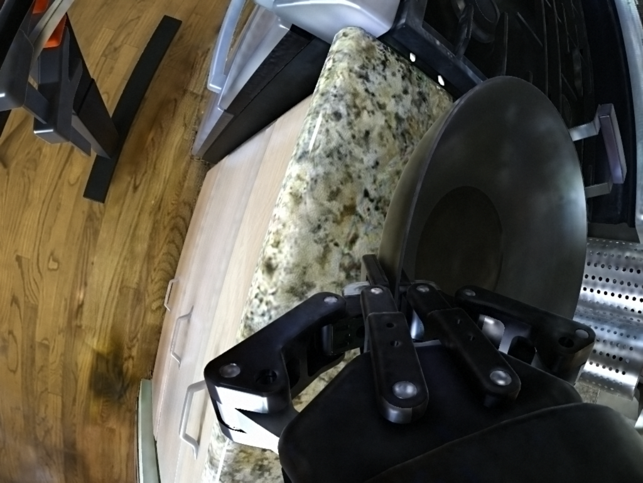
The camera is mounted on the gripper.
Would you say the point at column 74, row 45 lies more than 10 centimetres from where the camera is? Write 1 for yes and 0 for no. 1
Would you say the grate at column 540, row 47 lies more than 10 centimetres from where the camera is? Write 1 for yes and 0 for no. 1
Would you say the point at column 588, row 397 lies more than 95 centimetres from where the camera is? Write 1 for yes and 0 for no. 0
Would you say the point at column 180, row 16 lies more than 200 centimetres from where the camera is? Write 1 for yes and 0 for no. 0
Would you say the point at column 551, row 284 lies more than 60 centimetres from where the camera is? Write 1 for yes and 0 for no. 0
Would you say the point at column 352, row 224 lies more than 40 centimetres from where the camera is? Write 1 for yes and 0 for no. 0
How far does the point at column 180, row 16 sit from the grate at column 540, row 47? 114.4 centimetres
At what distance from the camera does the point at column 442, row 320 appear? 9.5 centimetres
